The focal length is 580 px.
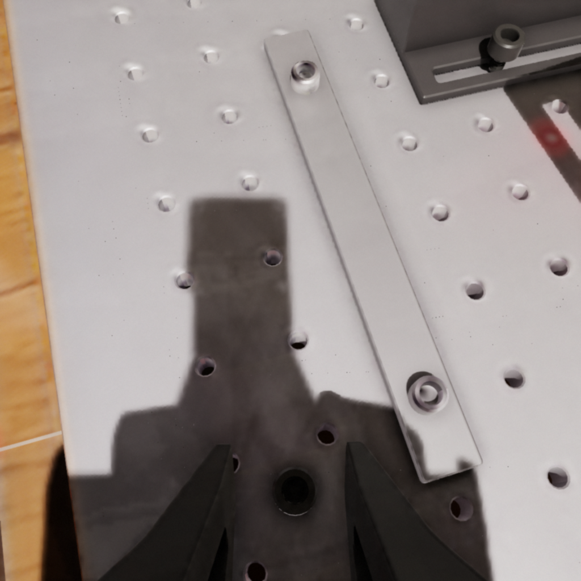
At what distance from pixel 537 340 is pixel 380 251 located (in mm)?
47

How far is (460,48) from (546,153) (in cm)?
4.4

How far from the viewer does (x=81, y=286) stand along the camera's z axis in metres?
0.158

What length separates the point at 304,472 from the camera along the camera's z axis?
124 millimetres

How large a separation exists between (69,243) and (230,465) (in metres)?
0.089

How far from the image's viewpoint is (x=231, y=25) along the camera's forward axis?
19.4 centimetres

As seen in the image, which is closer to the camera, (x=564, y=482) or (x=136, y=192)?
(x=564, y=482)

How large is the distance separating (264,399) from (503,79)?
0.123 m

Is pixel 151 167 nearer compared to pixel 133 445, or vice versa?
pixel 133 445

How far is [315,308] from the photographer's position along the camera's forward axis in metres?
0.155

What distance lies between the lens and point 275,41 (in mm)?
185

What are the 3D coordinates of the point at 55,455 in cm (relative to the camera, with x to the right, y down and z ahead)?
(-6.3, 4.4, 15.5)

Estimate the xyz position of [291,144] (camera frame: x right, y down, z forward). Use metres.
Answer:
(0.000, -0.044, 0.176)

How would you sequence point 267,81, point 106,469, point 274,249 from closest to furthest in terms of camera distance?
1. point 106,469
2. point 274,249
3. point 267,81

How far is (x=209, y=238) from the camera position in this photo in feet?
0.536

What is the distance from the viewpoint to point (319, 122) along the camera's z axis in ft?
0.568

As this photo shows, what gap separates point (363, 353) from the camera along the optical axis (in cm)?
15.0
